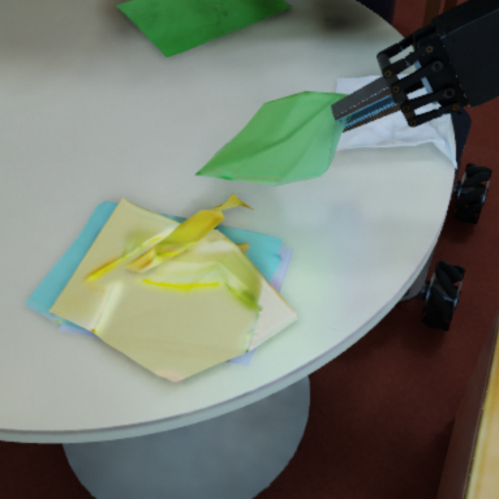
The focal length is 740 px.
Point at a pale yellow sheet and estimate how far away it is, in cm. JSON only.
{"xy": [228, 300], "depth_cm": 73.3}
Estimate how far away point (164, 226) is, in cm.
78.0
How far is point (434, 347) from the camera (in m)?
1.571
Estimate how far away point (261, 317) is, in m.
0.721
